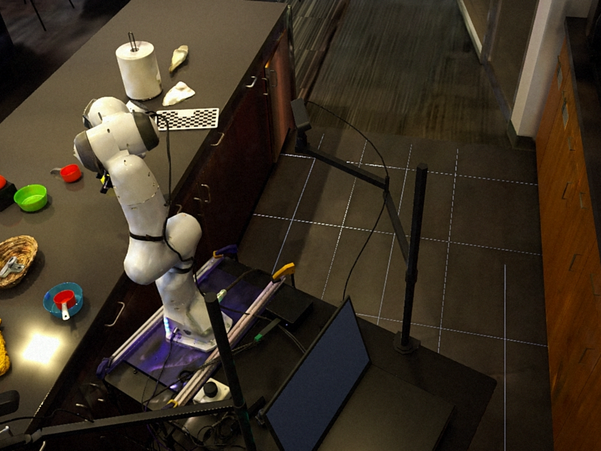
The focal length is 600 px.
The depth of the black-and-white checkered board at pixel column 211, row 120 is 2.63m.
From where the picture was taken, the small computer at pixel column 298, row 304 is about 1.92m away.
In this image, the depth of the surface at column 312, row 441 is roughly 1.51m.
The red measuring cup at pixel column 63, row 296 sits 1.93m from the camera.
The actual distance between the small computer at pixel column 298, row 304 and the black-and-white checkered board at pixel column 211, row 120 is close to 1.08m.
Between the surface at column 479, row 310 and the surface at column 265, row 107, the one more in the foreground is the surface at column 479, row 310.
